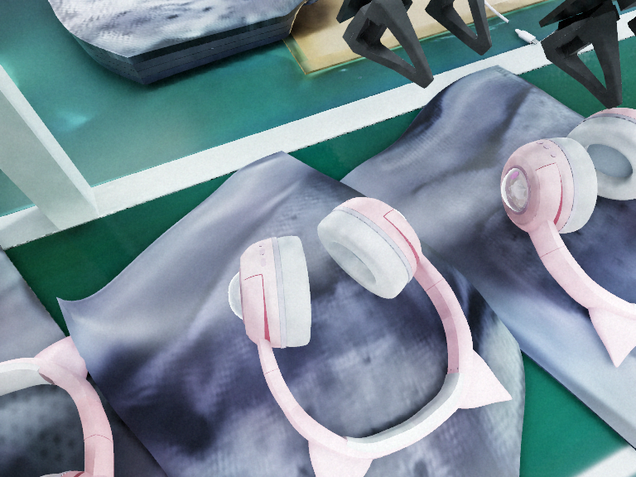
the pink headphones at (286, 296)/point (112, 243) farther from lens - point (112, 243)
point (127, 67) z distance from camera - 53.2 centimeters
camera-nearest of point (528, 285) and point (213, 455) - point (213, 455)
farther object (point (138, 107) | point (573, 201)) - point (138, 107)
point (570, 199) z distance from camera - 39.0 centimeters
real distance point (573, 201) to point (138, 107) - 47.8 centimeters
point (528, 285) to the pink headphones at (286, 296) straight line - 24.3 centimeters
